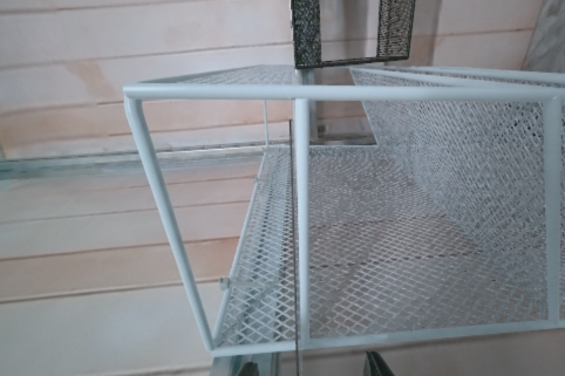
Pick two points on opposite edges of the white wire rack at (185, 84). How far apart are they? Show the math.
Actual size ≈ 16.5 cm
Opposite edges: (404, 65), (427, 338)
Size in the image = √((427 - 404)² + (338 - 65)²) = 274 px
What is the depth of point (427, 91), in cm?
6.5
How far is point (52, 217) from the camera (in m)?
0.315
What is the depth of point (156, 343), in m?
0.164
